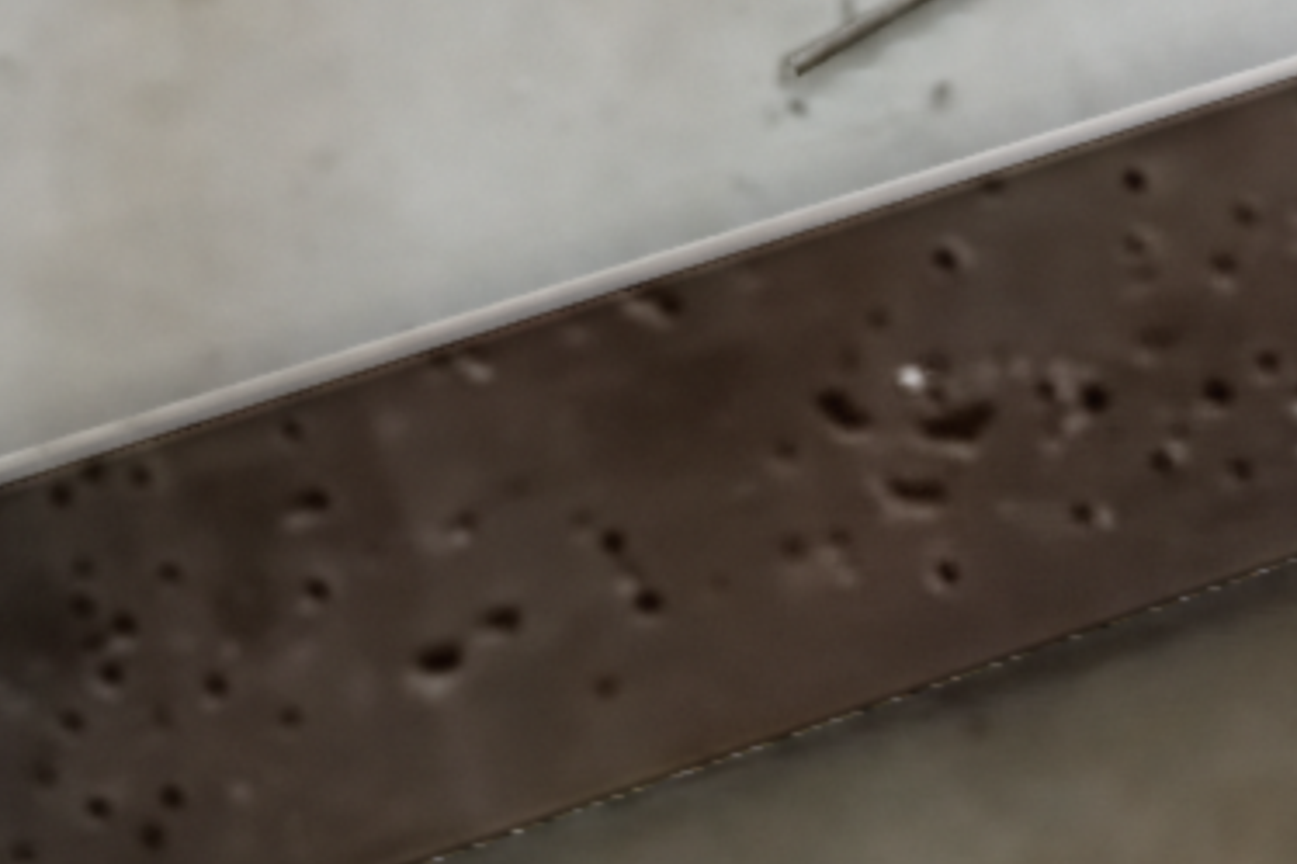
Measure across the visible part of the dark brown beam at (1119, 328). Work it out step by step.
Actual size: about 6.0 cm
Edge pixels: (1051, 132), (1210, 589)
Size in pixels = sqrt((1210 - 1051)^2 + (589 - 132)^2) = 484 px
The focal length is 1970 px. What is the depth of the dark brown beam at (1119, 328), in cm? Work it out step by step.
Distance from the camera = focal length * actual size / size in pixels = 1970 * 6.0 / 484 = 24.4 cm
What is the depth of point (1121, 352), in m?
0.24
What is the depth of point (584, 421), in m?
0.24
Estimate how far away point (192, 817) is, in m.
0.24
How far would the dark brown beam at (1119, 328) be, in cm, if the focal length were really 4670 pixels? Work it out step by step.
Distance from the camera = focal length * actual size / size in pixels = 4670 * 6.0 / 484 = 57.9 cm
